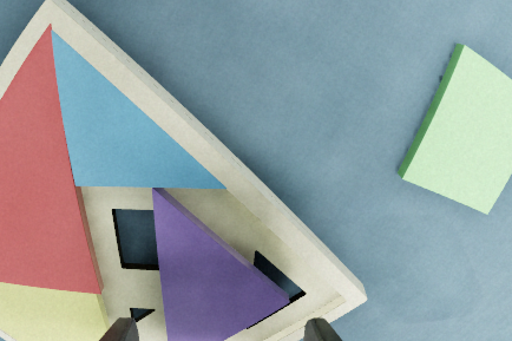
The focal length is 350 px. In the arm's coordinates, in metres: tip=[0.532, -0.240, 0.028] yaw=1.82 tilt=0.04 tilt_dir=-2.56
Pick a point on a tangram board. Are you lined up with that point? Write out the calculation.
Tangram board: at (270, 220)
Going straight down, the gripper lands at: (221, 296)
Gap right in the picture ~ 0.013 m
Gap up in the picture ~ 0.030 m
Picture right, in the arm's axes = (cos(yaw), sin(yaw)) = (cos(1.82), sin(1.82)) = (-0.247, 0.969)
Picture up, in the arm's axes = (-sin(yaw), cos(yaw)) = (-0.969, -0.247)
Move = gap right * picture right + gap up * picture up = 0.013 * (-0.247, 0.969) + 0.030 * (-0.969, -0.247) = (-0.032, 0.005) m
Target = tip + move = (0.532, -0.240) + (-0.032, 0.005) = (0.500, -0.235) m
Length of the move = sqrt((-0.032)**2 + 0.005**2) = 0.032 m
Lined up (within 0.02 m)? 0.032 >= 0.02, so no
